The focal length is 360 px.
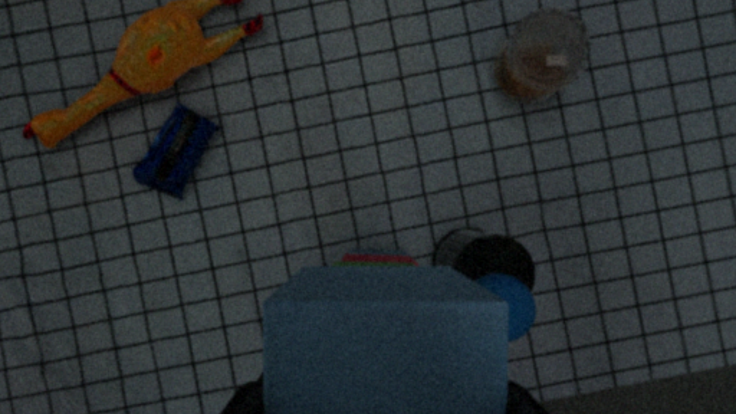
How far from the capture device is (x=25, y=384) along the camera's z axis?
453 mm

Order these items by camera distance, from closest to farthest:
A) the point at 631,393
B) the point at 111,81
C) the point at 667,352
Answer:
the point at 111,81 < the point at 667,352 < the point at 631,393

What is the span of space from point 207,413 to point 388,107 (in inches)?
17.95

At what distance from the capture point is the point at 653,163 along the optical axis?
1.554 ft

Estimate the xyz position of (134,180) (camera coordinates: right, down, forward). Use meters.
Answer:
(-0.300, -0.033, 0.465)

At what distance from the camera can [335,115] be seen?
0.471 meters

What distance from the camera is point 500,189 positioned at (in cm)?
47.0

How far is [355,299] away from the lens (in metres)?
0.104

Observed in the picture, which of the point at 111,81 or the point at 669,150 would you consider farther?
the point at 669,150

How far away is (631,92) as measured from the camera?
477 mm

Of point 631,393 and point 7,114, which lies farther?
point 631,393

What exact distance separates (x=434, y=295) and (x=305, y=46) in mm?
443

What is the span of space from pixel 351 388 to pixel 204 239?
0.417 metres

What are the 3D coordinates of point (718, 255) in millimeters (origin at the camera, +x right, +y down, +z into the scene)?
(448, 63, 470)

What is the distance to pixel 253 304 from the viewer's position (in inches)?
18.19

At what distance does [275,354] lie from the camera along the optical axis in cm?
10.1

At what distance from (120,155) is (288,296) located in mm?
473
